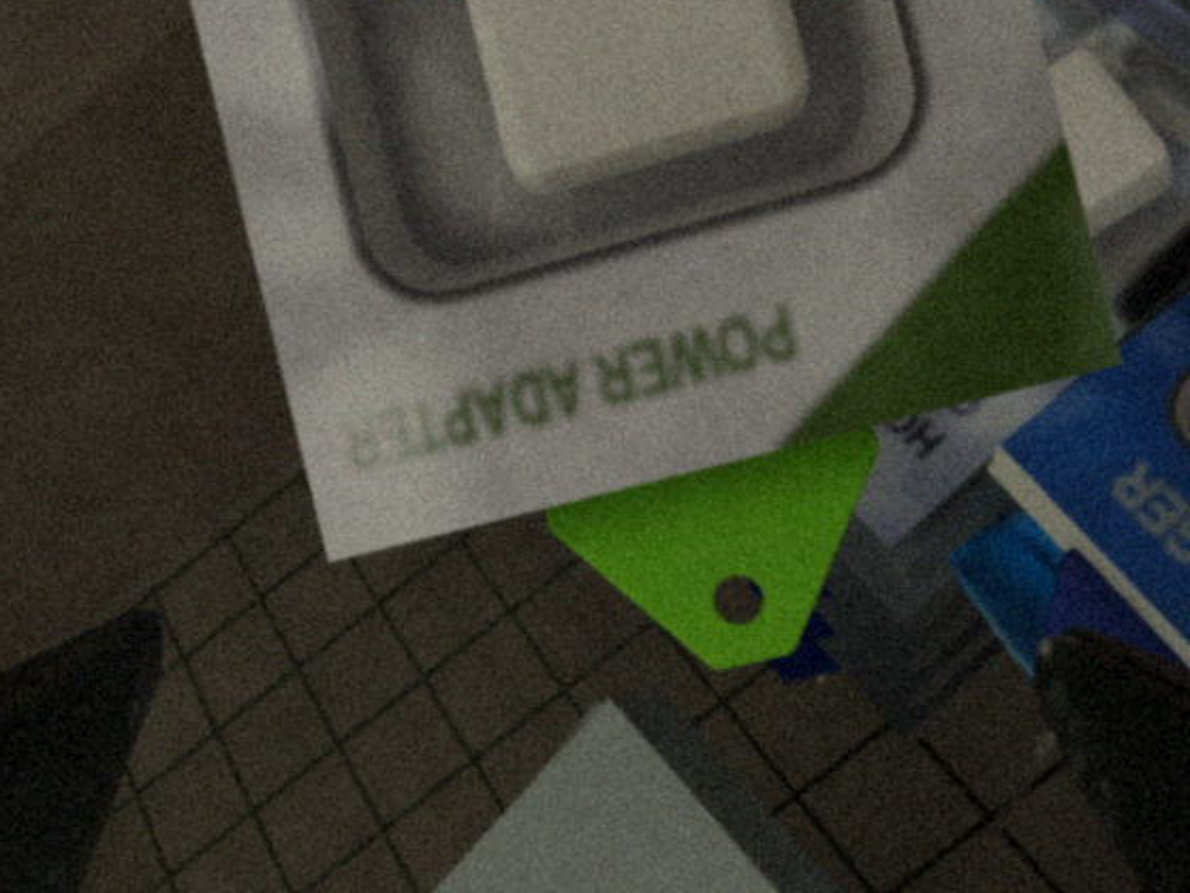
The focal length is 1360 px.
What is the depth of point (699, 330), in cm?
15.3
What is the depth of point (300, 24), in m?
0.160
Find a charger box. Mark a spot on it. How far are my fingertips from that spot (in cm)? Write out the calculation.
Where the fingertips would meet: pixel (593, 623), depth ≈ 13.4 cm
Charger box: pixel (746, 180), depth ≈ 15.2 cm
Ahead = object depth − fingertip depth = 15.2 − 13.4 = 1.8 cm
Right of the fingertips ≈ 1.9 cm
Down from the fingertips ≈ -4.8 cm
Distance = √(ahead² + right² + down²) = √(1.8² + 1.9² + (-4.8)²) = 5.5 cm
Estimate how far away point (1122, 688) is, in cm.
11.0
